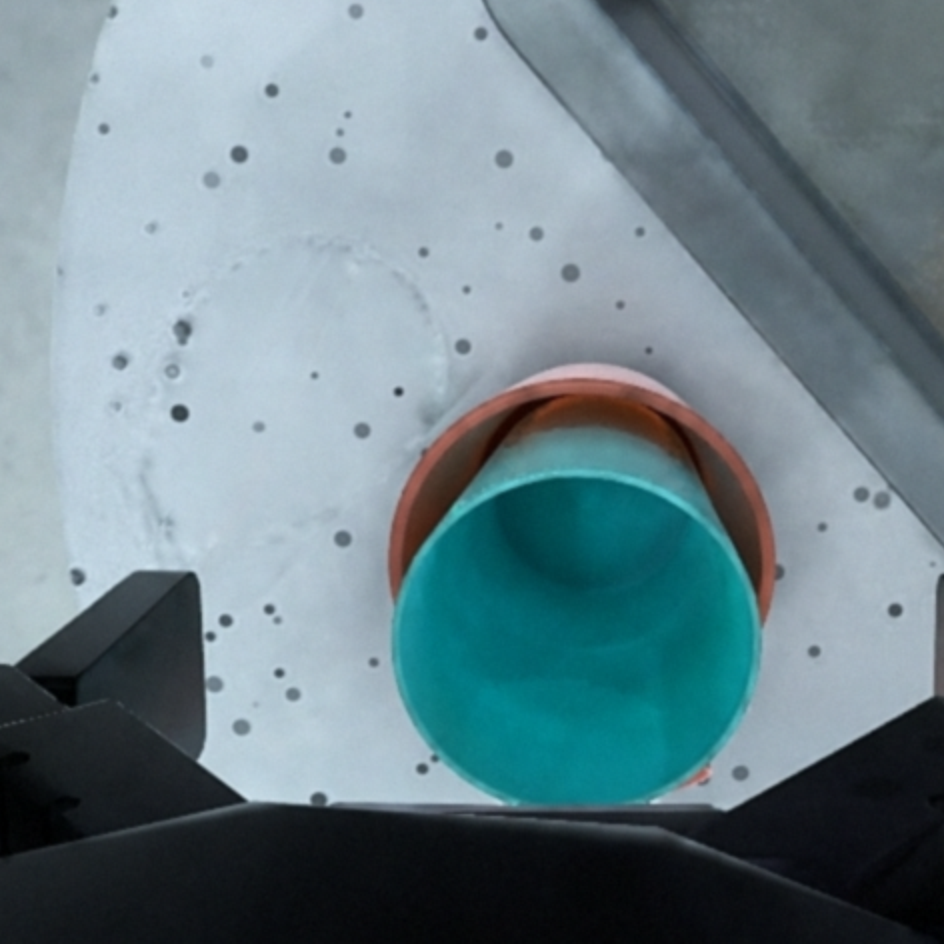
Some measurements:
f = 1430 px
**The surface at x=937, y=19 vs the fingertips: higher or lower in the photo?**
In the photo, the surface at x=937, y=19 appears higher than the fingertips.

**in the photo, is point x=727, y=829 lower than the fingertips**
Yes.

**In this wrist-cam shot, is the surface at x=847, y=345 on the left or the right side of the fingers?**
Right, as far as I can tell.

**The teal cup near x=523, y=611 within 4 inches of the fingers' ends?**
yes

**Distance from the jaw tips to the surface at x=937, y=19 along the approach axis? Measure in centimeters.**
Still 13.7 centimeters.

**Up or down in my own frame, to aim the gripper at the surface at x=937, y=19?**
Move up.

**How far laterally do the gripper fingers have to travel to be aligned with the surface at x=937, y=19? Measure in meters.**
0.070 meters to the right, more or less.

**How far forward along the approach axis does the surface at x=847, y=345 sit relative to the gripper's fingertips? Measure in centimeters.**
Around 7.2 centimeters forward.

